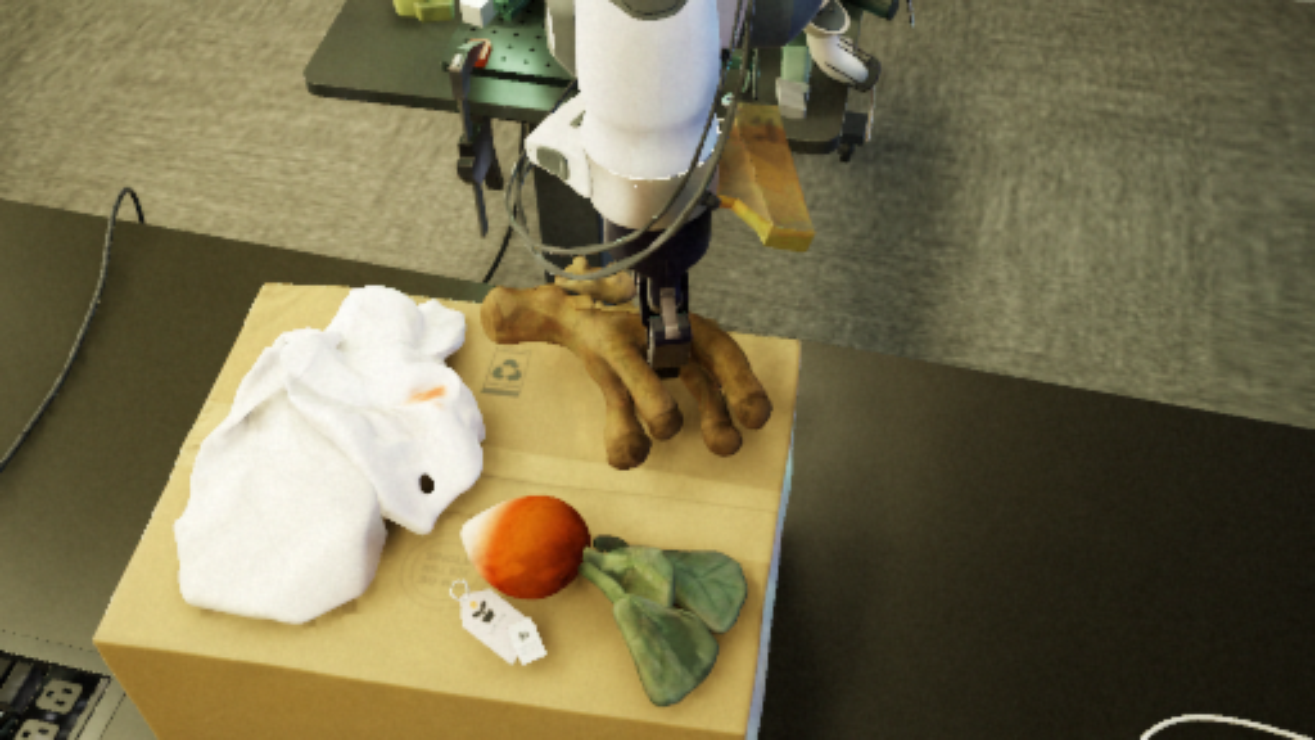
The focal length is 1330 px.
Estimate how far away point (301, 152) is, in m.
2.793
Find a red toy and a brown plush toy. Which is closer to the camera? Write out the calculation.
Red toy: pixel (532, 558), depth ~ 87.3 cm
Brown plush toy: pixel (609, 337), depth ~ 98.3 cm
Compare the depths: 87.3 < 98.3
Closer to the camera: red toy
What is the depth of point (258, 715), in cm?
97.2
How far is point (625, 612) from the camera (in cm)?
88.3
